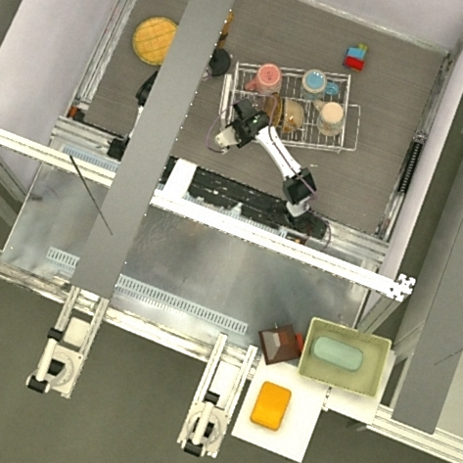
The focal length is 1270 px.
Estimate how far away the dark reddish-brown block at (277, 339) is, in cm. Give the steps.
Physical span ≈ 12.2 cm
Edge pixels: (275, 327), (283, 361)
Apparent span = √((283 − 275)² + (361 − 327)²) = 35 px
Depth = focal length × physical span ÷ apparent span = 1270 × 12.2 ÷ 35 = 442.7 cm
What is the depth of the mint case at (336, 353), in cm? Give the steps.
Physical span ≈ 17.6 cm
Edge pixels: (313, 344), (363, 364)
Apparent span = √((363 − 313)² + (364 − 344)²) = 54 px
Depth = focal length × physical span ÷ apparent span = 1270 × 17.6 ÷ 54 = 413.9 cm
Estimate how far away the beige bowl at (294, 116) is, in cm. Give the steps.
Physical span ≈ 10.3 cm
Edge pixels: (291, 131), (295, 101)
Apparent span = √((295 − 291)² + (131 − 101)²) = 30 px
Depth = focal length × physical span ÷ apparent span = 1270 × 10.3 ÷ 30 = 436.0 cm
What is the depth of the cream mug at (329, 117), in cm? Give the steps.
Physical span ≈ 8.8 cm
Edge pixels: (318, 117), (343, 117)
Apparent span = 343 − 318 = 25 px
Depth = focal length × physical span ÷ apparent span = 1270 × 8.8 ÷ 25 = 447.0 cm
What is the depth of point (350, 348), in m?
4.198
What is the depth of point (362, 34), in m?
4.539
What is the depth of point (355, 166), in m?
4.429
